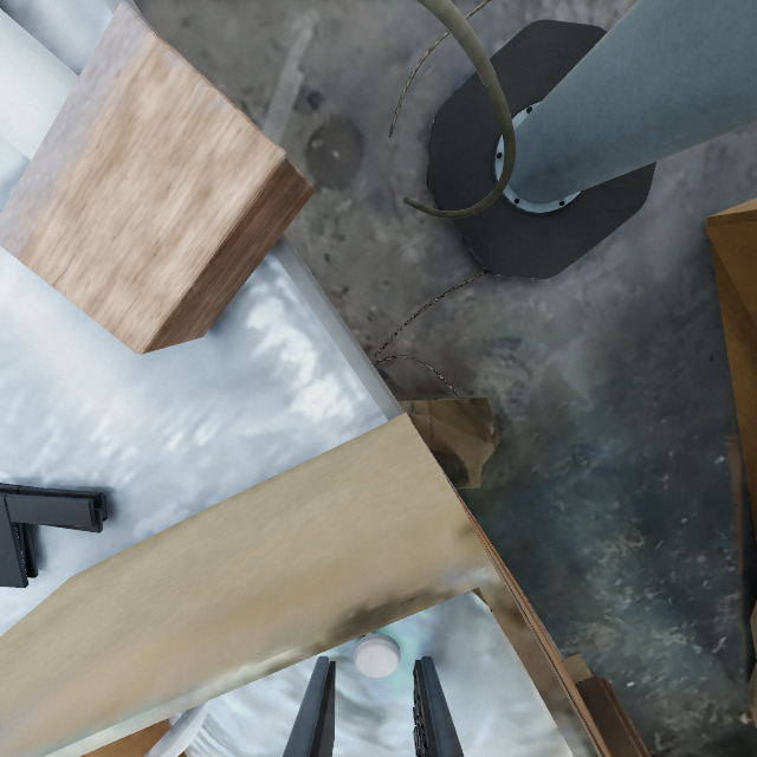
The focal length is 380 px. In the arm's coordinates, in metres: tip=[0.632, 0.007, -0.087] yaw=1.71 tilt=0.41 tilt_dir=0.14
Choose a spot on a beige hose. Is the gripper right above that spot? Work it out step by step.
Beige hose: at (487, 77)
Where the gripper would land: (375, 667)
Error right in the image ≈ 0.095 m
Error up in the image ≈ 0.303 m
Image right, in the arm's axes = (cos(yaw), sin(yaw)) = (cos(1.71), sin(1.71)) = (-0.139, 0.990)
Image up, in the arm's axes = (-sin(yaw), cos(yaw)) = (-0.990, -0.139)
Move = error right · image right + error up · image up = 0.095 · (-0.139, 0.990) + 0.303 · (-0.990, -0.139) = (-0.313, 0.052) m
New position = tip + move = (0.632, 0.007) + (-0.313, 0.052) = (0.319, 0.059) m
Distance to move = √((-0.313)² + 0.052²) = 0.317 m
Lined up (within 0.02 m)? 0.317 ≥ 0.02, so no
